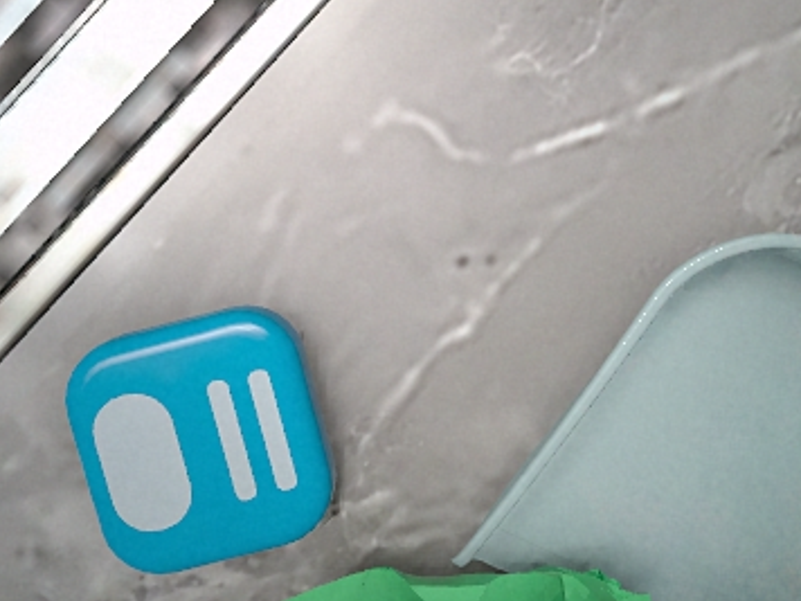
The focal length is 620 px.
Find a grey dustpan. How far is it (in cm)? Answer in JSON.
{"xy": [689, 469], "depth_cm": 16.5}
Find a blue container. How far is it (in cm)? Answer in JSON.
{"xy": [201, 399], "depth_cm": 14.9}
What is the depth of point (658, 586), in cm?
16.7
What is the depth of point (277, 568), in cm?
16.6
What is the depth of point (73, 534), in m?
0.164
